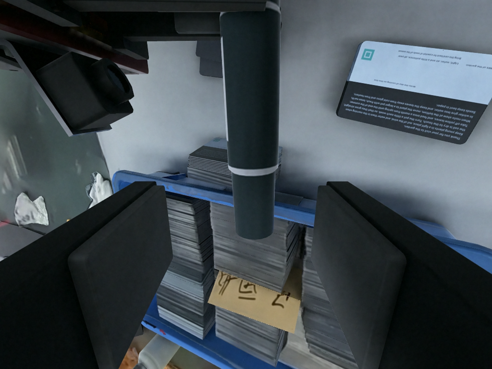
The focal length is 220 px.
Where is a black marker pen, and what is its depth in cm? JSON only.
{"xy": [260, 158], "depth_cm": 9.3}
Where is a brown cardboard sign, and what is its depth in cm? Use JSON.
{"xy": [283, 304], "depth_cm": 22.3}
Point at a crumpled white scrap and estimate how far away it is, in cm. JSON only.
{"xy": [30, 212], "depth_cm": 58.5}
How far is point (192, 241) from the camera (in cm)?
26.4
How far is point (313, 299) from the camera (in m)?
0.214
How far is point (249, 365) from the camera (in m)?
0.300
